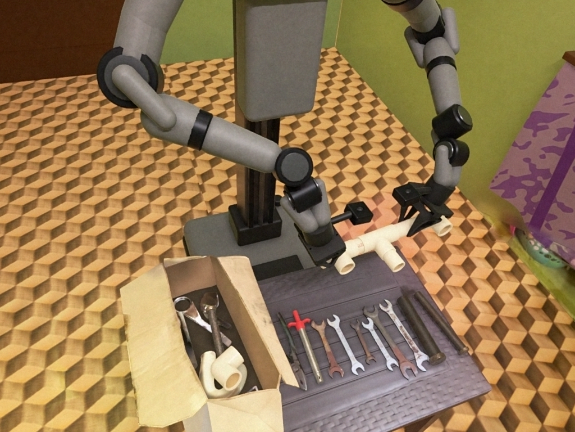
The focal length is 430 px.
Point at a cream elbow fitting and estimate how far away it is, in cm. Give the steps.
Pixel: (221, 364)
Endpoints: (217, 381), (241, 357)
Size in pixels = √((241 - 217)² + (381 - 357)²) = 34 px
Real size ≈ 6.1 cm
Distance from the camera = focal length × real size / size in pixels = 430 × 6.1 / 34 = 77.1 cm
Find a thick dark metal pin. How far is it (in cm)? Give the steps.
Pixel: (424, 341)
Endpoints: (401, 295), (440, 363)
Size in pixels = √((440 - 401)² + (363 - 295)²) = 78 px
Real size ≈ 17.6 cm
Distance from the camera = focal length × real size / size in pixels = 430 × 17.6 / 78 = 97.0 cm
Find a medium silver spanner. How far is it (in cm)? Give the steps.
Pixel: (347, 350)
Endpoints: (333, 321), (357, 368)
Size in pixels = √((357 - 333)² + (368 - 321)²) = 53 px
Real size ≈ 12.2 cm
Distance from the camera = focal length × real size / size in pixels = 430 × 12.2 / 53 = 99.0 cm
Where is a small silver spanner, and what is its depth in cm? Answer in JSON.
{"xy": [374, 336], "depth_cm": 100.9}
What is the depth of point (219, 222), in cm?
153.2
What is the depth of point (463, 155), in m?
0.865
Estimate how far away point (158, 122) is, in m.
0.634
